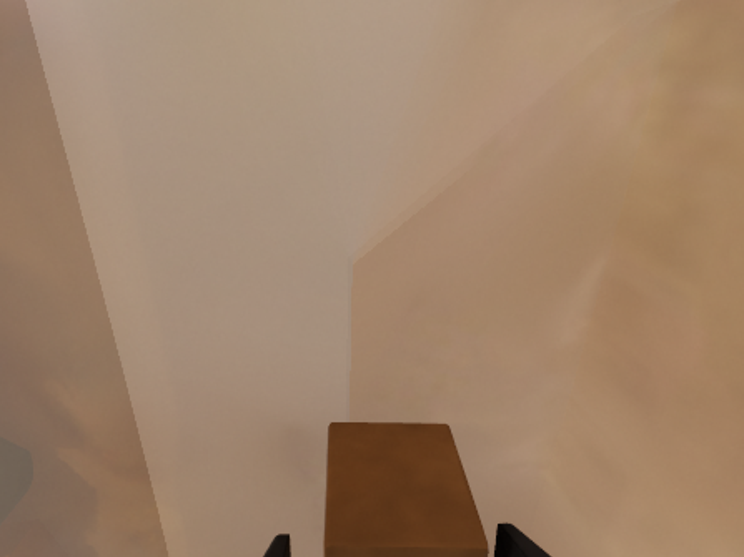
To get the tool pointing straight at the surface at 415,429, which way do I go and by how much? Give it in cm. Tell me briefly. 0.6 centimetres to the right and 2.5 centimetres up, roughly.
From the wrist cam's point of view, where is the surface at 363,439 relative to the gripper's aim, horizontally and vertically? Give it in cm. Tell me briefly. 0.7 centimetres to the left and 2.5 centimetres up to line up with the surface at 363,439.
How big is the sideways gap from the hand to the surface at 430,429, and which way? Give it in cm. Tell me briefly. Maybe 1.0 centimetres to the right.
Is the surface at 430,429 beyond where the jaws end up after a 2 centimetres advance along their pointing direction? No
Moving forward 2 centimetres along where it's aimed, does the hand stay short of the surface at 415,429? No
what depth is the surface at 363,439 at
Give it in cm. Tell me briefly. Roughly 9.3 centimetres from the viewpoint.
